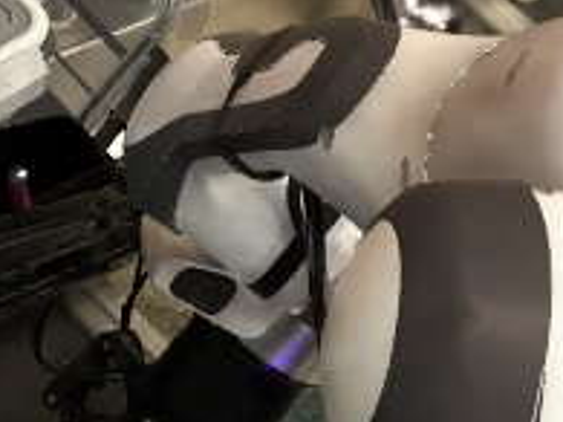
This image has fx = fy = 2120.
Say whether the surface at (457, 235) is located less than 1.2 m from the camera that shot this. yes
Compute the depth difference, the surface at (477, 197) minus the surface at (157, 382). Looks like -0.555 m.
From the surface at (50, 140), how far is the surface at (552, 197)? ~0.695 m
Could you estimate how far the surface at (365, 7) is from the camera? Maybe 1.798 m.
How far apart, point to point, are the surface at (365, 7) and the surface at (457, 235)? roughly 1.232 m
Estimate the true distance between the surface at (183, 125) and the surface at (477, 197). That's roughly 0.355 m.
